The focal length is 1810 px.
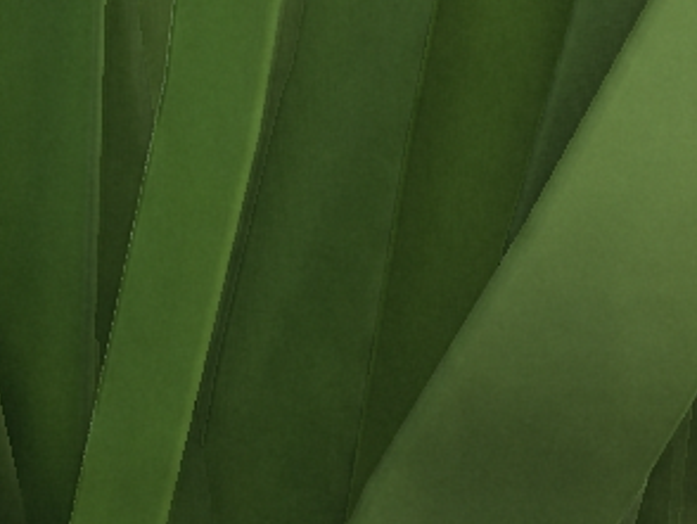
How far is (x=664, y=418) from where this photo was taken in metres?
0.07

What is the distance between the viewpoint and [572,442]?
0.07m

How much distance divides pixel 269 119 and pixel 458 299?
1.3 centimetres

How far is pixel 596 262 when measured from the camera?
7.0 centimetres

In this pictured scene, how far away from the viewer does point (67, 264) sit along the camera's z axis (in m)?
0.08

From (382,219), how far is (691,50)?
0.02 metres

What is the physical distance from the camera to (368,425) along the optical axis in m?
0.09

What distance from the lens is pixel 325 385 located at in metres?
0.08

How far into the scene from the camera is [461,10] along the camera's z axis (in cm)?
8.1

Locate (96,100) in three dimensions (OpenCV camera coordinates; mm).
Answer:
(-11, -7, 78)

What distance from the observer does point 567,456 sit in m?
0.07

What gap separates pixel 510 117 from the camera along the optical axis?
0.268ft

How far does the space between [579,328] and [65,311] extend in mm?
24

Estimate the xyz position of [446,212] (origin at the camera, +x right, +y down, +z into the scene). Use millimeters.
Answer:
(5, -2, 84)

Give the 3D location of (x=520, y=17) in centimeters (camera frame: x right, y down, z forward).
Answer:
(0.8, -1.1, 8.0)
